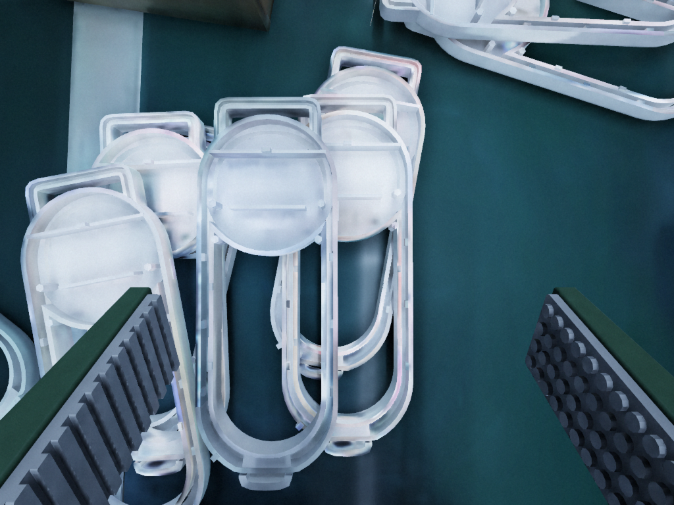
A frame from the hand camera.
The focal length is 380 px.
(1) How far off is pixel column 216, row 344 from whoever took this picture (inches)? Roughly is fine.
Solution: About 7 in.
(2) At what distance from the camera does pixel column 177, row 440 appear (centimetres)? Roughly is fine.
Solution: About 18 cm.
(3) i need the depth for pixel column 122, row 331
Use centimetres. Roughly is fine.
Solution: About 7 cm.
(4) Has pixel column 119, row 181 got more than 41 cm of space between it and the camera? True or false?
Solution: False.
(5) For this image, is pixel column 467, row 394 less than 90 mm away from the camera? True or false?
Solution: False.
